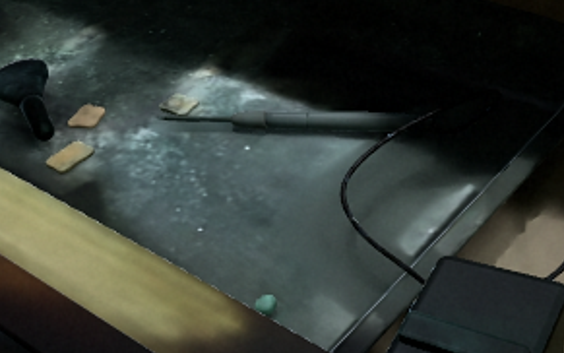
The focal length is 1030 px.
Operator: How far is it from pixel (x=132, y=61) over to pixel (x=344, y=291)?
[A] 23.2 centimetres
[B] 44.2 centimetres
Robot: [A] 23.2 centimetres
Operator: Is pixel (x=493, y=220) at a shallower depth than pixel (x=90, y=35)?
[A] Yes
[B] No
Robot: [A] Yes
Operator: Can you measure pixel (x=90, y=35) to pixel (x=305, y=22)?
[A] 13.6 centimetres
[B] 6.3 centimetres
Robot: [A] 13.6 centimetres
Operator: Depth difference? pixel (x=349, y=14) vs. pixel (x=464, y=200).
[A] 13.5 centimetres
[B] 6.2 centimetres
Robot: [A] 13.5 centimetres
Operator: Depth difference? pixel (x=305, y=22) vs. pixel (x=344, y=291).
[A] 74.9 centimetres
[B] 16.9 centimetres
[C] 35.6 centimetres
Robot: [B] 16.9 centimetres
